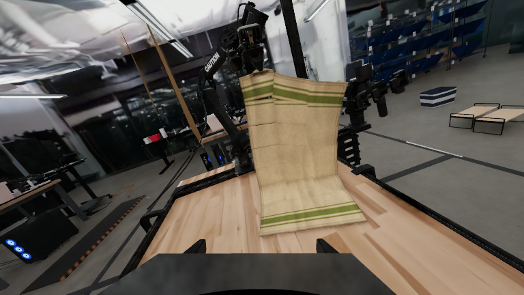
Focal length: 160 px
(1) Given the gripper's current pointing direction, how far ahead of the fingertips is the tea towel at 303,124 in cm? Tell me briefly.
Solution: About 36.4 cm, forward only.
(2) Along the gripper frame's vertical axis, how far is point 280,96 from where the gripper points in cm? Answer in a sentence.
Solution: Go 15.8 cm up.
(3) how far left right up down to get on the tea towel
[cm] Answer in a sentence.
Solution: Move 12.1 cm to the right and 8.1 cm up.
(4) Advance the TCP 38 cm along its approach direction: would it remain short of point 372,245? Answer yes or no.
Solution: no
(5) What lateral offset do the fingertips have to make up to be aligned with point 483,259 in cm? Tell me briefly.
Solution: Around 35.3 cm to the right.
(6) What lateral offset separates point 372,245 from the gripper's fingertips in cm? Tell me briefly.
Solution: For point 372,245: 22.2 cm to the right.
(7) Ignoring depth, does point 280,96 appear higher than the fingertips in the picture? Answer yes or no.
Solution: Yes.
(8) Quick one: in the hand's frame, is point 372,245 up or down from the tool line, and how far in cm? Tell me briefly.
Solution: 15.5 cm down relative to the gripper axis.
